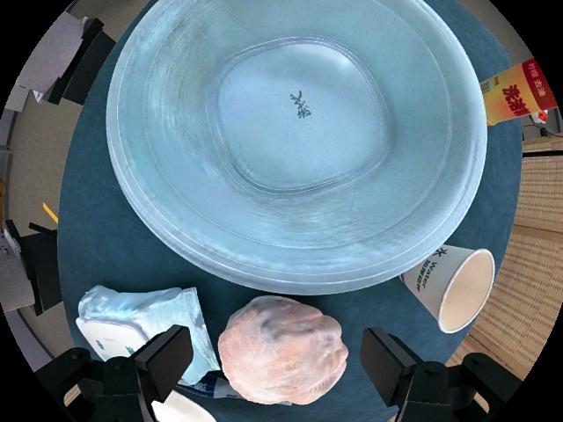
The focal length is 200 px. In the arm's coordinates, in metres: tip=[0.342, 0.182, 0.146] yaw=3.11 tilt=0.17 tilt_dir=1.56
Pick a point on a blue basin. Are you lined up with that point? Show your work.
Blue basin: at (214, 128)
Where the gripper would land: (278, 271)
Gap right in the picture ≈ -0.060 m
Gap up in the picture ≈ 0.134 m
Picture right, in the arm's axes = (cos(yaw), sin(yaw)) = (cos(3.11), sin(3.11)) = (-1.000, 0.032)
Picture up, in the arm's axes = (-sin(yaw), cos(yaw)) = (-0.032, -1.000)
Move = gap right × picture right + gap up × picture up = -0.060 × (-1.000, 0.032) + 0.134 × (-0.032, -1.000) = (0.056, -0.136) m
New position = tip + move = (0.342, 0.182) + (0.056, -0.136) = (0.398, 0.046) m
Length of the move = √(0.056² + (-0.136)²) = 0.147 m
Lined up (within 0.02 m)? 0.147 ≥ 0.02, so no
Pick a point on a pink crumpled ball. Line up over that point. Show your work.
Pink crumpled ball: at (266, 342)
Where the gripper would land: (278, 271)
Gap right in the picture ≈ -0.006 m
Gap up in the picture ≈ -0.020 m
Picture right, in the arm's axes = (cos(yaw), sin(yaw)) = (cos(3.11), sin(3.11)) = (-1.000, 0.032)
Picture up, in the arm's axes = (-sin(yaw), cos(yaw)) = (-0.032, -1.000)
Move = gap right × picture right + gap up × picture up = -0.006 × (-1.000, 0.032) + (-0.020) × (-0.032, -1.000) = (0.007, 0.020) m
New position = tip + move = (0.342, 0.182) + (0.007, 0.020) = (0.349, 0.202) m
Length of the move = √(0.007² + 0.020²) = 0.021 m
Lined up before moving (within 0.02 m)? 0.021 ≥ 0.02, so no
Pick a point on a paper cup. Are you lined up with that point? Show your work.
Paper cup: at (463, 270)
Where the gripper would land: (278, 271)
Gap right in the picture ≈ 0.183 m
Gap up in the picture ≈ 0.004 m
Picture right, in the arm's axes = (cos(yaw), sin(yaw)) = (cos(3.11), sin(3.11)) = (-1.000, 0.032)
Picture up, in the arm's axes = (-sin(yaw), cos(yaw)) = (-0.032, -1.000)
Move = gap right × picture right + gap up × picture up = 0.183 × (-1.000, 0.032) + 0.004 × (-0.032, -1.000) = (-0.183, 0.002) m
New position = tip + move = (0.342, 0.182) + (-0.183, 0.002) = (0.159, 0.184) m
Length of the move = √((-0.183)² + 0.002²) = 0.183 m
Lined up (within 0.02 m)? 0.183 ≥ 0.02, so no
